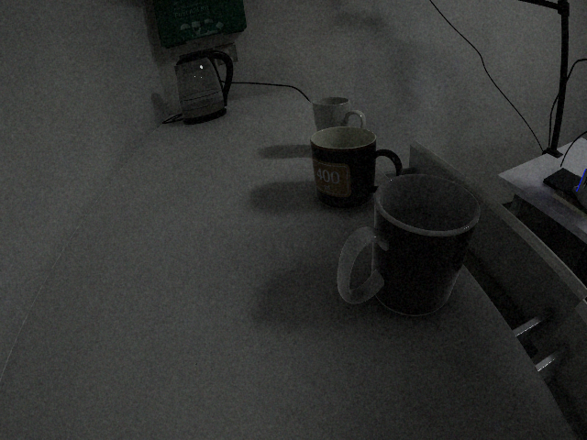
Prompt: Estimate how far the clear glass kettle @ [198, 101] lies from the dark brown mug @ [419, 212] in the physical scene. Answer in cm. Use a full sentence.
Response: A string stretched from the dark brown mug @ [419, 212] to the clear glass kettle @ [198, 101] would measure 83.1 centimeters.

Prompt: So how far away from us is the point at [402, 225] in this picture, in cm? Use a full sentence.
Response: From the lens, the point at [402, 225] is about 19.2 centimeters away.

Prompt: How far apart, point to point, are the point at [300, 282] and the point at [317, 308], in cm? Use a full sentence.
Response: The 3D distance between the point at [300, 282] and the point at [317, 308] comes to 3.9 centimeters.

